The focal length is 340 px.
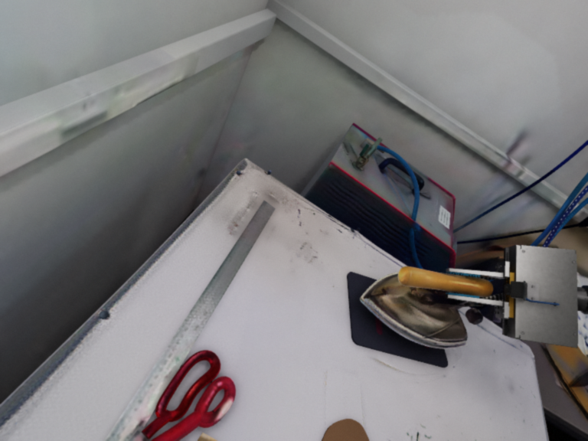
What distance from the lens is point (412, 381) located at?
58.1cm

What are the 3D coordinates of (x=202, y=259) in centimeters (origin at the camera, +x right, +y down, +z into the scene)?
(-14.5, 6.3, 54.6)

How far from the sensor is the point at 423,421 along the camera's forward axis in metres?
0.544

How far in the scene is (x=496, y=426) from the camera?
0.601m

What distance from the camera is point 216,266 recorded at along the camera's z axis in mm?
550

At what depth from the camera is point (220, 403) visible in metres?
0.425

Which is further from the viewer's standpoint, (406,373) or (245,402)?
(406,373)

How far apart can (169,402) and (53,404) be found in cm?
11.7

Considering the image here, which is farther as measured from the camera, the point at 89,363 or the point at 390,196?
the point at 390,196

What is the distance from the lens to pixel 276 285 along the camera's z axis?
57.7cm

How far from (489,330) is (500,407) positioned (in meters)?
0.166

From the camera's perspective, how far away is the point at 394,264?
745 millimetres

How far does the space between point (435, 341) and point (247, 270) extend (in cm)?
34.0

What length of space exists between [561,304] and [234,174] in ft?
1.941

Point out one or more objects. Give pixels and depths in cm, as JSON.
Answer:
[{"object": "red handled scissors", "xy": [143, 433], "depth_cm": 37.5}, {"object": "iron", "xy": [422, 311], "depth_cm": 58.1}, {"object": "long metal ruler", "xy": [211, 300], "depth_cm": 50.9}]

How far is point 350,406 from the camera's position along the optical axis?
0.506m

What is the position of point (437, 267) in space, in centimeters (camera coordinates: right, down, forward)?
(38.0, 12.5, 91.2)

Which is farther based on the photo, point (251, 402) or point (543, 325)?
point (543, 325)
